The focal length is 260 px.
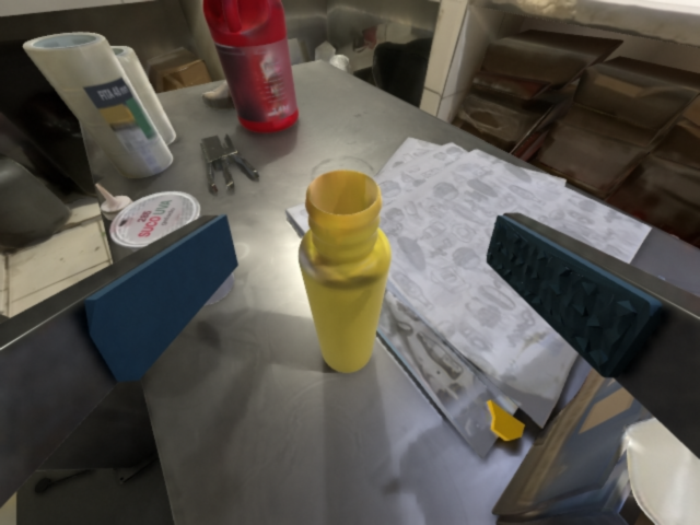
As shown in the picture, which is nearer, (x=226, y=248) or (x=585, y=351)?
(x=585, y=351)

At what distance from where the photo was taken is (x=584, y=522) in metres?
0.136

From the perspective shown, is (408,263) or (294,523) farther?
(408,263)

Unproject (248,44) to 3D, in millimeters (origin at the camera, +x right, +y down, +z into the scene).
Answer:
(-170, -366, 438)

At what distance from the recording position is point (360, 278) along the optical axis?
134mm

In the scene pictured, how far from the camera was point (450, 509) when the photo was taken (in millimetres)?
205

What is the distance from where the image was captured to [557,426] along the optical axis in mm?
230

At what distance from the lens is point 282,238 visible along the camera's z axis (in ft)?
1.242

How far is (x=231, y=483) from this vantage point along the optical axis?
21.4cm

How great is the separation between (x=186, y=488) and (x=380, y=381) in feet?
0.599

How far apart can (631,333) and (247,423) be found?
27.6cm

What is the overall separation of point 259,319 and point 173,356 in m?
0.093

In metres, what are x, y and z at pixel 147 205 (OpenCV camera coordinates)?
(-0.195, -0.055, 0.251)

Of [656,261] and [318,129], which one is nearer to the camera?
[656,261]

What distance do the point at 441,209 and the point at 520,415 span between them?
282 mm

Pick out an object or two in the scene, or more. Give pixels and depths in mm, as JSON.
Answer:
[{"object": "small yellow block", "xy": [505, 421], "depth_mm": 229}, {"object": "large red jug", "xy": [251, 58], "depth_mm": 454}, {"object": "yellow squeeze bottle", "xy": [334, 268], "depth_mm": 134}]

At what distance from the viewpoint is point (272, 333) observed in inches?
11.51

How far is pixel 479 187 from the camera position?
0.442 metres
